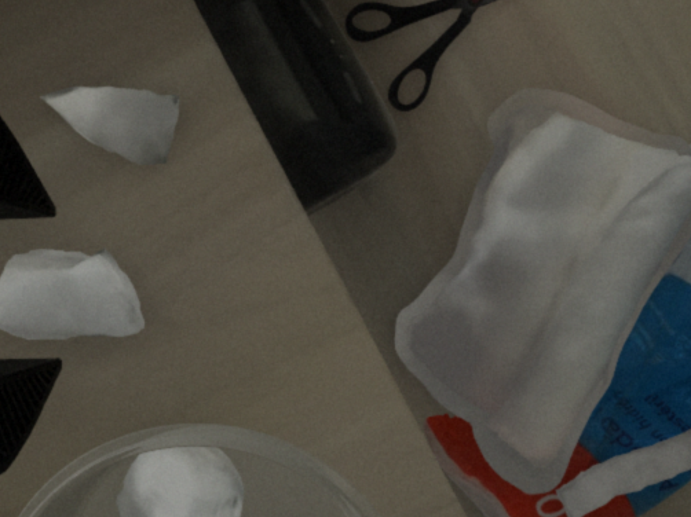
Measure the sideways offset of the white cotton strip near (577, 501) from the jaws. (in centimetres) right 30.0 centimetres
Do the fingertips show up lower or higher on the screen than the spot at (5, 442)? higher
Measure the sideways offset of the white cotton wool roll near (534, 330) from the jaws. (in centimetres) right 26.1 centimetres
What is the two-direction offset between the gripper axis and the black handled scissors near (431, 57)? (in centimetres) right 19.0 centimetres, up 18.3 centimetres
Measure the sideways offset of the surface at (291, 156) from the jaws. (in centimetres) right 8.1 centimetres
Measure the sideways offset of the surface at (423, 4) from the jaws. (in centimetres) right 18.3 centimetres
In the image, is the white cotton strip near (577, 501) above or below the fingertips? below
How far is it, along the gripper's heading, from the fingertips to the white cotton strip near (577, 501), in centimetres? 28.3 centimetres
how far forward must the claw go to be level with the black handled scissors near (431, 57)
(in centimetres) 31.2 centimetres
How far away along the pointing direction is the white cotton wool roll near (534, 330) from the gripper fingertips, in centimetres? 27.2 centimetres
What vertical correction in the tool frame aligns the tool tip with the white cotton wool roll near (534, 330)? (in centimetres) down 3.3 centimetres
